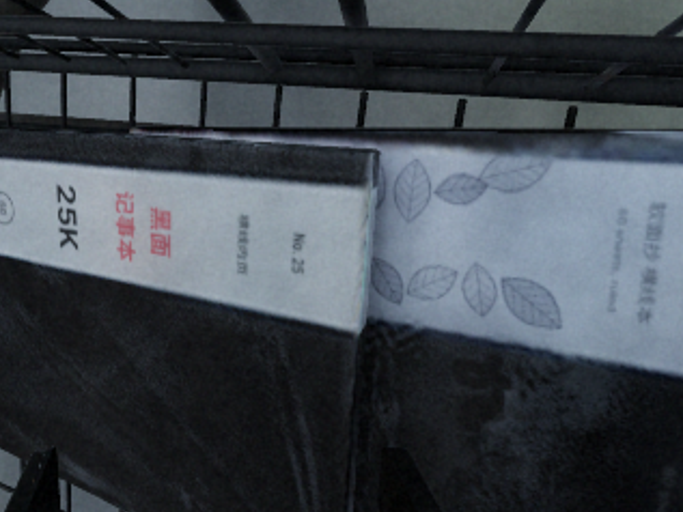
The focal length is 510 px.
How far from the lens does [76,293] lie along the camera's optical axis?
0.18m

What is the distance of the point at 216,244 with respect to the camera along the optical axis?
6.15 inches

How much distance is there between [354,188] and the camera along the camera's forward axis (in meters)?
0.14

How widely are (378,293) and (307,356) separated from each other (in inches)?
1.17

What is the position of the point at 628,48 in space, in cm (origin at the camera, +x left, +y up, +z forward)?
(-4.3, 3.6, 9.6)

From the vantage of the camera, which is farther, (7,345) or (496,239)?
(7,345)

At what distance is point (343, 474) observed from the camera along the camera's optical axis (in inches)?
6.51

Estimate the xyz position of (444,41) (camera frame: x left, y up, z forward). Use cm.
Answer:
(-1.6, 4.0, 9.7)

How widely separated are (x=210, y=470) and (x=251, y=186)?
100 mm

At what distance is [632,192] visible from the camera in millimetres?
152

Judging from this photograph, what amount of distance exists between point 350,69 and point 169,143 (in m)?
0.06

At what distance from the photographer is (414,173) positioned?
15.7cm

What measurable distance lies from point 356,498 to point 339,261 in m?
0.09

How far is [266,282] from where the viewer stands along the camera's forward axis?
0.16 meters

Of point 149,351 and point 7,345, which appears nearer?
point 149,351

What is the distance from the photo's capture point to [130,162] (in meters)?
0.16
